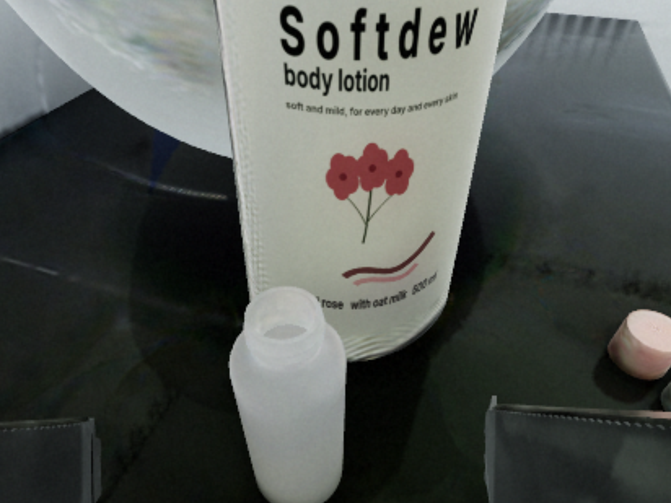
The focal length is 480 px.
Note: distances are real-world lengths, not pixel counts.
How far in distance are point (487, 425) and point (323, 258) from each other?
0.102 m

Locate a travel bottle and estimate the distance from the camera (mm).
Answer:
[298,412], 121 mm

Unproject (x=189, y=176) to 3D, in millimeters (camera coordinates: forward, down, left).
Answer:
(328, -51, 101)

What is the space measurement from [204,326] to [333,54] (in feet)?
0.497

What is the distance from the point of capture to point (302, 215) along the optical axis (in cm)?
15.7

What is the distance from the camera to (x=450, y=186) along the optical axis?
164 millimetres

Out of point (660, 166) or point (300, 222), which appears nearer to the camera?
point (300, 222)

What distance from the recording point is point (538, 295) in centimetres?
24.6

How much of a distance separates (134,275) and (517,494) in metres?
0.235

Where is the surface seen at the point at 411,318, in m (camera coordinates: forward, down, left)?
(0.201, 0.028, -0.032)

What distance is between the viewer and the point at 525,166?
0.340 metres

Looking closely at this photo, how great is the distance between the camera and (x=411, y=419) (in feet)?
0.634

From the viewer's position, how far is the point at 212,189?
0.317 m

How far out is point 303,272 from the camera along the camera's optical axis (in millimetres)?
175

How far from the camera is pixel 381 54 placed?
12.2cm

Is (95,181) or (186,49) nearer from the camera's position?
(186,49)

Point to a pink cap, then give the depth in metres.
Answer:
[655,337], 0.200 metres

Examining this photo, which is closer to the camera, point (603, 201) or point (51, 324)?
point (51, 324)

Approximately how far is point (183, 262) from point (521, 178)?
230 millimetres
